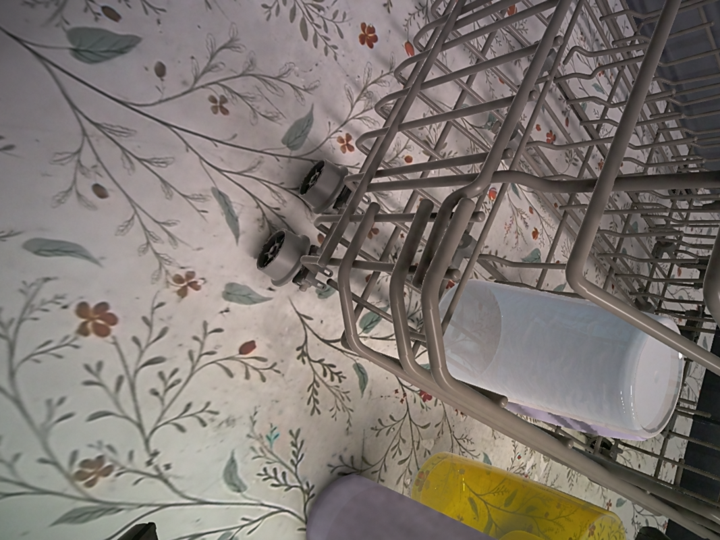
farther-by the point at 392,15 vs the point at 71,382:
101mm
depth to the wire dish rack located at 293,250:
268mm
the point at 195,219 camera range:
268mm
3D distance between the wire dish rack located at 293,250 and the point at 40,503:
174mm
depth margin the point at 642,158 over the point at 40,503:
356mm
the point at 462,72 depth value:
228mm
